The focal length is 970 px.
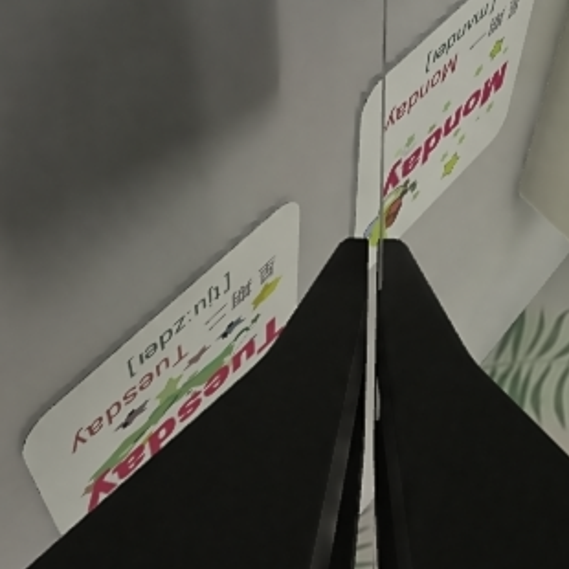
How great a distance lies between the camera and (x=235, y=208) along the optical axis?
0.249 meters

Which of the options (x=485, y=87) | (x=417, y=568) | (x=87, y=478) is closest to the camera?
(x=417, y=568)

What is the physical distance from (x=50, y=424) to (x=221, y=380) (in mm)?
76

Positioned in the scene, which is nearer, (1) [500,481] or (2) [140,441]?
(1) [500,481]

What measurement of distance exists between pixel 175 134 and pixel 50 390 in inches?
2.63

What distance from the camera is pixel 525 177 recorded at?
457 millimetres

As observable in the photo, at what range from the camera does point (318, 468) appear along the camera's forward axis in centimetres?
6.6

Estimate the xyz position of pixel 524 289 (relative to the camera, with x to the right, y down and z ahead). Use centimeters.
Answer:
(16.1, 0.3, 63.9)

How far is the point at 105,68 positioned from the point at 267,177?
0.262 feet

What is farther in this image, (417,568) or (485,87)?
(485,87)

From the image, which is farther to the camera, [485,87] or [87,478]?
[485,87]

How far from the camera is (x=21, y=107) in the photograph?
168mm

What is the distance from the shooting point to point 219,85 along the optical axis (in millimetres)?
211

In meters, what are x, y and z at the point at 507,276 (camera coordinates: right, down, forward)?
(0.134, -0.005, 0.571)

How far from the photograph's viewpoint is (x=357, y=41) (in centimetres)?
24.9

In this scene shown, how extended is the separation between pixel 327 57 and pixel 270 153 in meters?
0.028

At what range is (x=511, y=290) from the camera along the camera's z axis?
60.7 cm

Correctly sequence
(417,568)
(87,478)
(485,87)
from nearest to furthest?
(417,568) < (87,478) < (485,87)

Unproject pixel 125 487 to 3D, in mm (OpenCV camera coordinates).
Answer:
(-10, 13, 65)

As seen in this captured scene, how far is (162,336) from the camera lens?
25.2cm

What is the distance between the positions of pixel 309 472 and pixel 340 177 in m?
0.229

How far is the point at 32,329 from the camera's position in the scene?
0.209m
